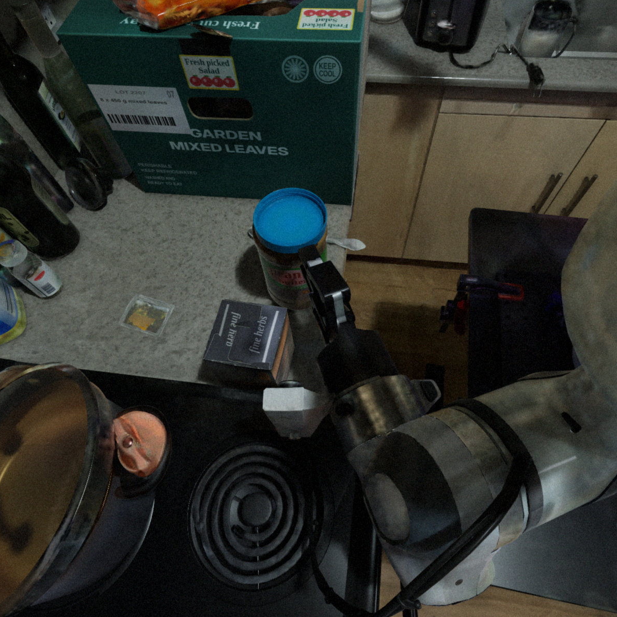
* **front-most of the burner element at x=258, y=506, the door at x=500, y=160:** The burner element
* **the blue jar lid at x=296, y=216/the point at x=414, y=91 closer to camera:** The blue jar lid at x=296, y=216
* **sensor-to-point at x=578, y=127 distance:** 102.8 centimeters
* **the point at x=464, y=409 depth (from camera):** 29.5 centimeters
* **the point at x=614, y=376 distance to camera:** 10.7 centimeters
